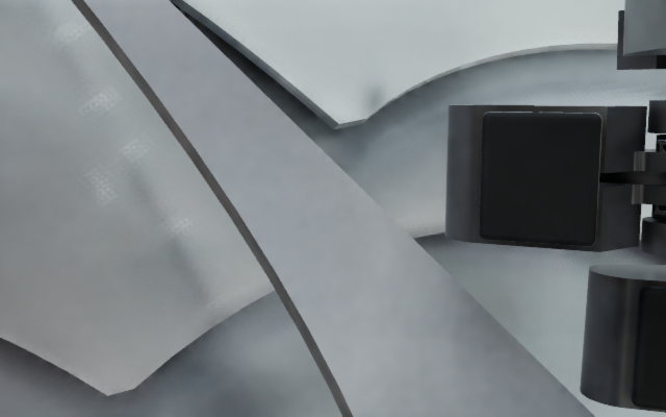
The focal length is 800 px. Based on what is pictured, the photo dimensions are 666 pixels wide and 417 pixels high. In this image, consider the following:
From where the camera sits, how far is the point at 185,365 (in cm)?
19.5

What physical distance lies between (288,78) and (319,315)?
2.90 inches

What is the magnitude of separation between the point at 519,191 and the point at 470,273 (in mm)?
97

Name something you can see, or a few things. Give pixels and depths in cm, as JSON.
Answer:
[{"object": "light grey tapering offcut", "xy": [391, 305], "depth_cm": 13.6}]

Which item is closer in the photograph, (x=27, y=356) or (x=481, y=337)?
(x=481, y=337)

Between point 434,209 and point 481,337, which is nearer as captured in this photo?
point 481,337

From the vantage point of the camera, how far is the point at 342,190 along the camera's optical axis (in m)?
0.138

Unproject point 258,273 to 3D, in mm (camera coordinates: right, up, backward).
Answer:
(-17, -15, -189)

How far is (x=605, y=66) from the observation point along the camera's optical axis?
0.225 metres

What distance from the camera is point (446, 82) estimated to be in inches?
8.27

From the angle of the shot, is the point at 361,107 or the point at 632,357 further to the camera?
the point at 361,107

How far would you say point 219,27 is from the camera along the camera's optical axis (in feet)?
0.610

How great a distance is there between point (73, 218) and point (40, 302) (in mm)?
20

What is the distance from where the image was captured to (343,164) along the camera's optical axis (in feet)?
0.651

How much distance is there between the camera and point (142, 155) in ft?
0.605

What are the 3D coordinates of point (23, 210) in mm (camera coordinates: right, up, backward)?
(-68, 0, -175)

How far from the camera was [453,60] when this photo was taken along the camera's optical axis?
0.665 feet

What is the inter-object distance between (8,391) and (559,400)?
121 millimetres
